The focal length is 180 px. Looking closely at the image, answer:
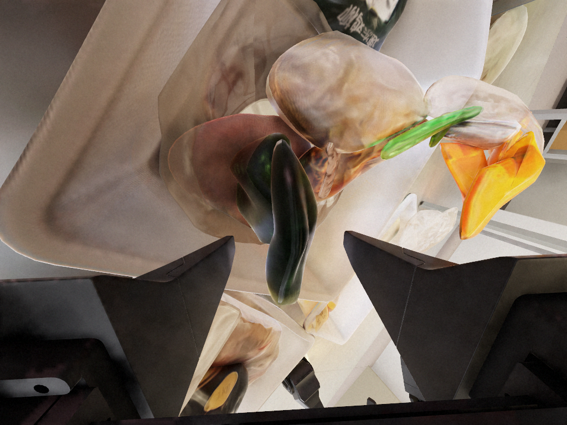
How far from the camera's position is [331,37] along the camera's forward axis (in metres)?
0.200

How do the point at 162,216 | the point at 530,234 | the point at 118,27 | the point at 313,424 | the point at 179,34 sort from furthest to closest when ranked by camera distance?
1. the point at 530,234
2. the point at 162,216
3. the point at 179,34
4. the point at 118,27
5. the point at 313,424

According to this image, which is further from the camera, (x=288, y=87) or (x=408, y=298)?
(x=288, y=87)

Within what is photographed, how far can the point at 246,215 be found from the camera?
0.676ft

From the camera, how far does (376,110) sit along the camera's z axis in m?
0.180

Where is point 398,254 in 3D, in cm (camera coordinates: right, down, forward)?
(4.4, 1.6, 6.8)

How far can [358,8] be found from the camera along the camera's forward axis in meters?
0.235

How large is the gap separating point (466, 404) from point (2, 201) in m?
0.179

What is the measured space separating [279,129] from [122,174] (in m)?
0.192

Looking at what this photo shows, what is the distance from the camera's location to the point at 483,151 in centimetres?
18.8

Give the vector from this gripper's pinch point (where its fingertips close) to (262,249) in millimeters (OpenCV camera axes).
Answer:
(-36, 39, 160)

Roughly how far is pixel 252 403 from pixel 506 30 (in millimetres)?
1238

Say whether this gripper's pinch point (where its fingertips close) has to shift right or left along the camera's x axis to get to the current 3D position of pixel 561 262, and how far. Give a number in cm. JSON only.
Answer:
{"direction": "right", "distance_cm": 5.2}

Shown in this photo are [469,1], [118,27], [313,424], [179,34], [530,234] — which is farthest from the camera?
[530,234]

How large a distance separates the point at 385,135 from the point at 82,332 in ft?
0.783

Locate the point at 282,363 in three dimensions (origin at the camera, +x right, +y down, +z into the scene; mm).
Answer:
(-3, 362, 423)

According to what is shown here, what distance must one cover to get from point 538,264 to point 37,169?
0.588 feet

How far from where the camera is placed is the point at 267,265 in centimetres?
10.5

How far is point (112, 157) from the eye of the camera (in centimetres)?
12.6

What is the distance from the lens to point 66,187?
0.315 feet

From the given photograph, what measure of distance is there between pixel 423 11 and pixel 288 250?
0.429 m

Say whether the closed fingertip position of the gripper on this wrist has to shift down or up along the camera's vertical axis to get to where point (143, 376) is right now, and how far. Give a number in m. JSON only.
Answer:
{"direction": "down", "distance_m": 0.023}

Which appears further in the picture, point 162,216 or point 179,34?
point 162,216

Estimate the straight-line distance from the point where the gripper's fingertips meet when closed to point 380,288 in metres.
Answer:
0.053

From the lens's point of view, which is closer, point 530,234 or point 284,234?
point 284,234

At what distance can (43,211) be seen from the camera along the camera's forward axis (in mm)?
92

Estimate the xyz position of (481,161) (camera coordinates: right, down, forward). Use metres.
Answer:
(0.213, -0.055, 0.190)
